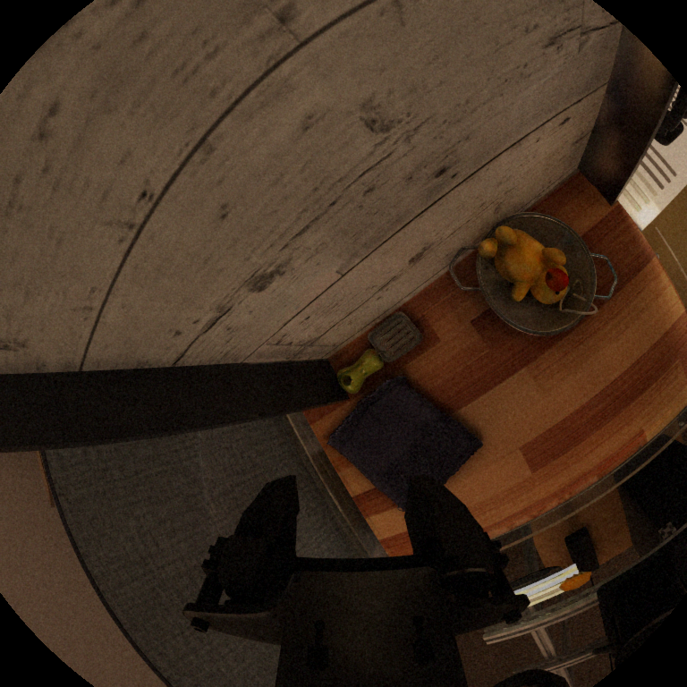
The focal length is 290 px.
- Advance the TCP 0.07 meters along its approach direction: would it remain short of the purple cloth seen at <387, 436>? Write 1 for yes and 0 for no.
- 1
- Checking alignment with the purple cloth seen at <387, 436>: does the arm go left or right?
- The purple cloth seen at <387, 436> lies to the gripper's right.
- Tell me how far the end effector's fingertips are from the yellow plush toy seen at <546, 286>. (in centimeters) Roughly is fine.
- Measured from the fingertips, the yellow plush toy seen at <546, 286> is 19 centimeters away.
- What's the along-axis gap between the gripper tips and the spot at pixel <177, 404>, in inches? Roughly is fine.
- In the pointing direction, the distance still to close between the jaws and the spot at pixel <177, 404> is 1 inch.
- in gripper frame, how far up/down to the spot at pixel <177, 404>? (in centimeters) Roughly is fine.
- For the arm to point straight at the spot at pixel <177, 404>, its up/down shift in the tool frame is 3 centimeters up.
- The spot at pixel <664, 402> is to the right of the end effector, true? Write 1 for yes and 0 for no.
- 1
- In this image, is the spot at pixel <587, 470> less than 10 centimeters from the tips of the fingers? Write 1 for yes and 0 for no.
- 0
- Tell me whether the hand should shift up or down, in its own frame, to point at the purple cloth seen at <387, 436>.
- In the gripper frame, the vertical direction toward the purple cloth seen at <387, 436> is down.
